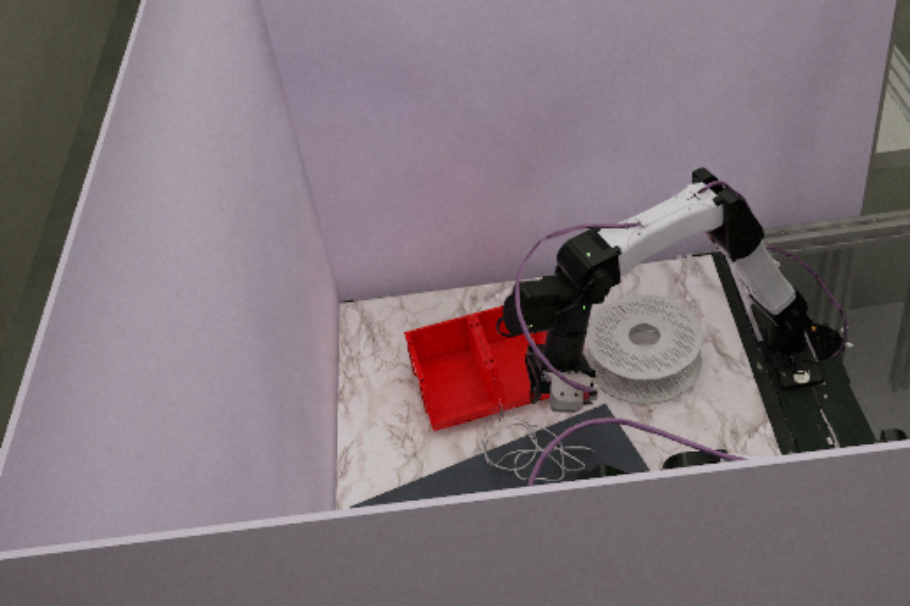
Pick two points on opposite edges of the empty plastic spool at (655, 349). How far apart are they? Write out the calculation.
Real size ≈ 19.0 cm
Edges: (588, 349), (700, 349)
Size in pixels = 700 − 588 = 112 px
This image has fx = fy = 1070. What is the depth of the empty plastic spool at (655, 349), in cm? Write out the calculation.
Depth = focal length × real size ÷ size in pixels = 1070 × 19.0 ÷ 112 = 181.5 cm
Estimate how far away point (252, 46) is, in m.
1.533
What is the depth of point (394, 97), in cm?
179.8
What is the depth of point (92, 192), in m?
0.821
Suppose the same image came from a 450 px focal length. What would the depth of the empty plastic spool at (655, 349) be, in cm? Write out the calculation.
Depth = focal length × real size ÷ size in pixels = 450 × 19.0 ÷ 112 = 76.3 cm
